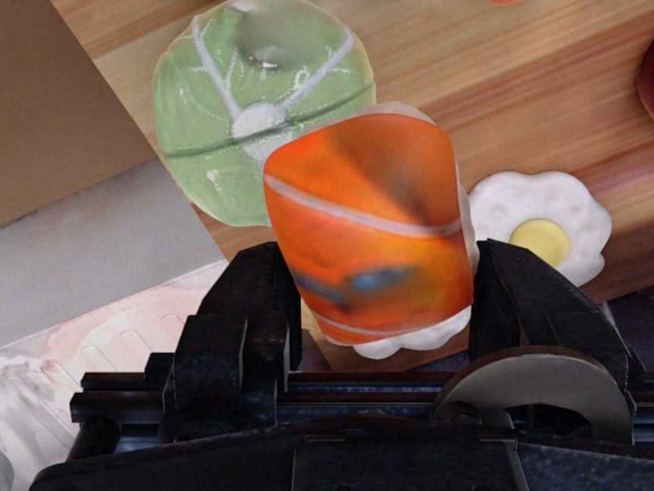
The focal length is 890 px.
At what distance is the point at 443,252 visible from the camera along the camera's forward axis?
0.15 metres

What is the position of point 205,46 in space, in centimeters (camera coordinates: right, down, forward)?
(-3.0, -4.9, 22.1)

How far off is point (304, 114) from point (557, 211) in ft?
0.40

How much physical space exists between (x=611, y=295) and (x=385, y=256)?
214 millimetres

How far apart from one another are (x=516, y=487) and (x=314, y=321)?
0.20 metres

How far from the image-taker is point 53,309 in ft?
1.14

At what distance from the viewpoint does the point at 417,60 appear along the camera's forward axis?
10.84 inches

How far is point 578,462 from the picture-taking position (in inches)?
4.57

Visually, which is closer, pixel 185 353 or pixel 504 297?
pixel 185 353

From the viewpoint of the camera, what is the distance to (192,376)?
12.8cm

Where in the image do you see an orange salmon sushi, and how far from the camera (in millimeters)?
(415,254), 146 millimeters

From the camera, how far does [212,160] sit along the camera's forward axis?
22.2 centimetres

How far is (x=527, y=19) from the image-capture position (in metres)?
0.27

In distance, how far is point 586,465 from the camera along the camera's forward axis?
116mm

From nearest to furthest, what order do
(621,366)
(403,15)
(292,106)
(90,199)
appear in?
(621,366), (292,106), (403,15), (90,199)

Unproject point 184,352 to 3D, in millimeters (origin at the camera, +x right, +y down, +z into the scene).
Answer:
(-21, 15, 129)

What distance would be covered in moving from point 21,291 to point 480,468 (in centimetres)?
30.2

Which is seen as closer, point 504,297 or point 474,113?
point 504,297
